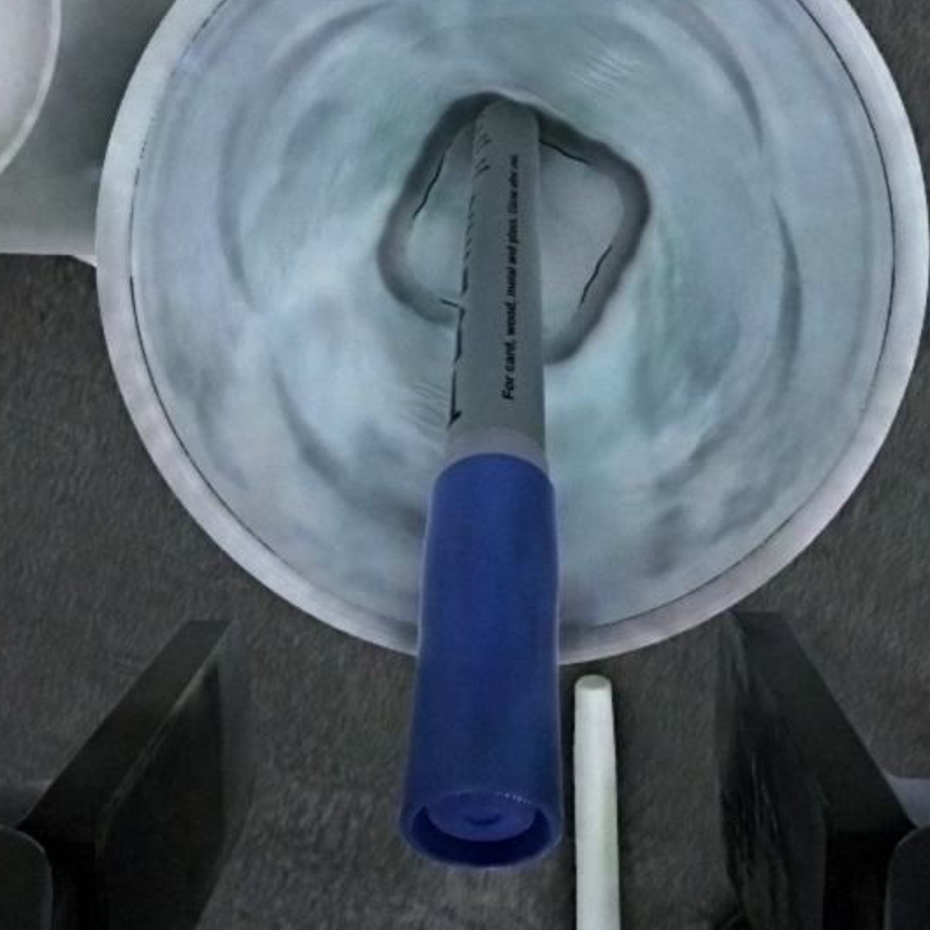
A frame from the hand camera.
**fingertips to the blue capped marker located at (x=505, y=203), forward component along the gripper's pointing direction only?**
approximately 8.1 cm

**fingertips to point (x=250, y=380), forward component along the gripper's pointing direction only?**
approximately 4.1 cm

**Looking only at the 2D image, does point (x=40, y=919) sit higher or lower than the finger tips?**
lower

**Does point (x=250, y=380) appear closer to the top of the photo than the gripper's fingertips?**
yes

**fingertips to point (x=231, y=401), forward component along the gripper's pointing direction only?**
approximately 3.2 cm

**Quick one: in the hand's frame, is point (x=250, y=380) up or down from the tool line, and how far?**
up 2.8 cm

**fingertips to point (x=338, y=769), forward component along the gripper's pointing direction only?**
approximately 13.7 cm

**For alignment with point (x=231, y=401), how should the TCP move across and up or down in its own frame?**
left 3.6 cm, then up 2.7 cm

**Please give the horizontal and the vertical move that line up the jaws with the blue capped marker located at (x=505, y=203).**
right 0.2 cm, then up 5.3 cm

